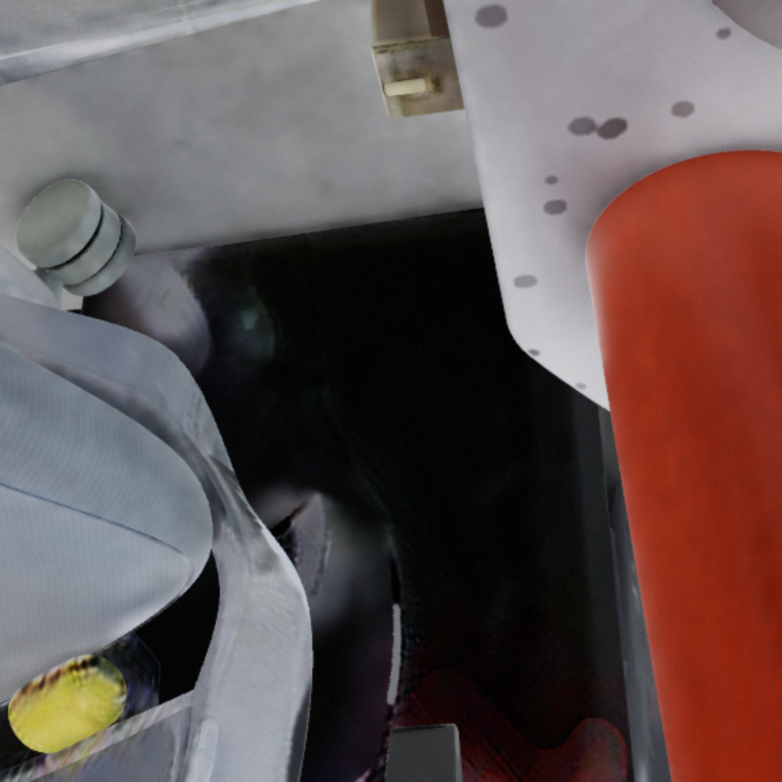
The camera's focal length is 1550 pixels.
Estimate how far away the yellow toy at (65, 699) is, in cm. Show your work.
Physical size ~ 3.3 cm
Edges: (51, 669), (85, 738)
Size in the image = sqrt((85 - 51)**2 + (738 - 669)**2) = 77 px
Depth = focal length * physical size / size in the image = 1550 * 3.3 / 77 = 66.4 cm
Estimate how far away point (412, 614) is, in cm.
89.5
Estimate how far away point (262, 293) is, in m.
1.049
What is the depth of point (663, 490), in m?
0.166
